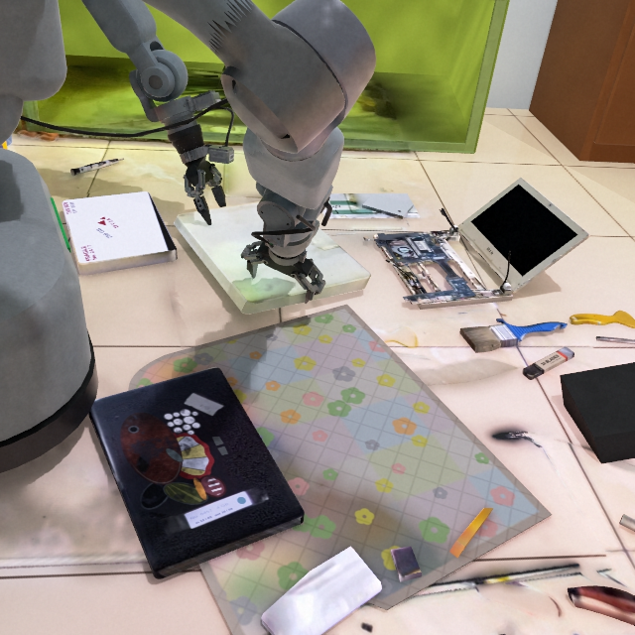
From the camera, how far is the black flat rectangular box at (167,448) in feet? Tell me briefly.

Maybe 3 ft.

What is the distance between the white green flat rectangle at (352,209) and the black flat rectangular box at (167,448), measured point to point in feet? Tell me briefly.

Looks like 3 ft.

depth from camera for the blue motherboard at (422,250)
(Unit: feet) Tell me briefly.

4 ft from the camera.

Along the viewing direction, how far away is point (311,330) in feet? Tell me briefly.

The depth is 4 ft.

